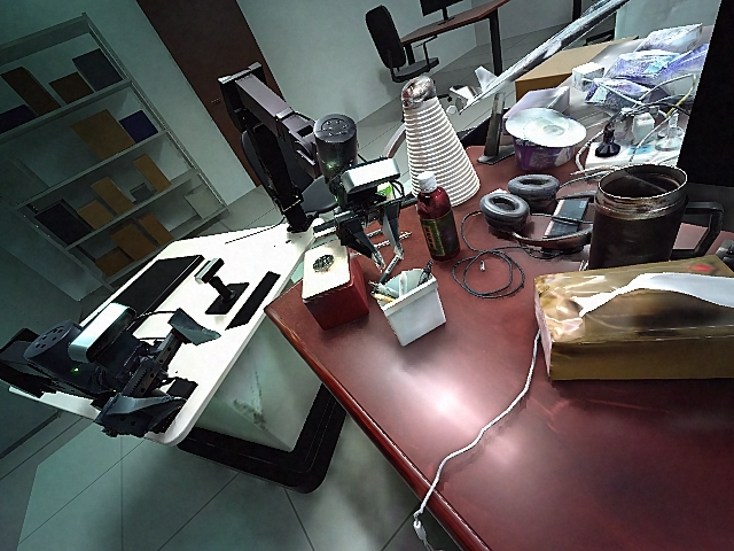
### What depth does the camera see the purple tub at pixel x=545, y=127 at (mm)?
644 millimetres.

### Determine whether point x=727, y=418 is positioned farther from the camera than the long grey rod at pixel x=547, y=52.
No.

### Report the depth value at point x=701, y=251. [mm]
359 millimetres.

